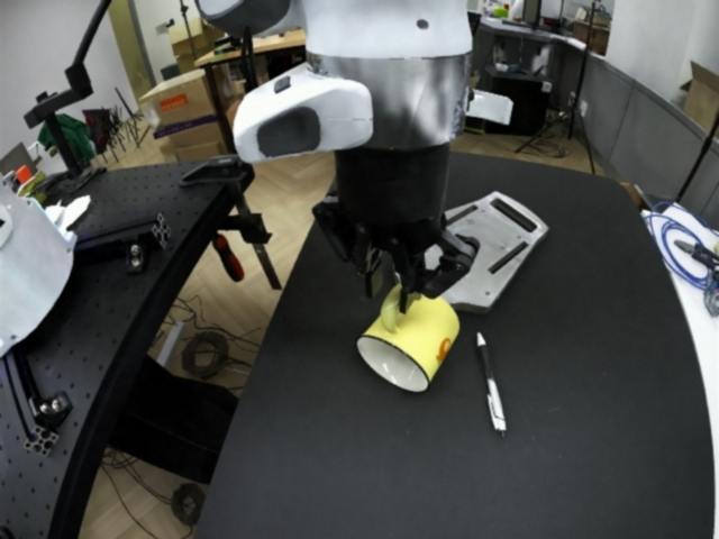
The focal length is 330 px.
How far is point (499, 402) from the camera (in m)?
0.330
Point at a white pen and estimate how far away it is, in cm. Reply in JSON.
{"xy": [485, 362], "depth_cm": 36.5}
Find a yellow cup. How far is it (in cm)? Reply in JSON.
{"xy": [402, 348], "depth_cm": 30.1}
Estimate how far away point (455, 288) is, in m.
0.429
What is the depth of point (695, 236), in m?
0.494
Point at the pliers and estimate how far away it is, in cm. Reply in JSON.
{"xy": [685, 247], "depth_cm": 46.8}
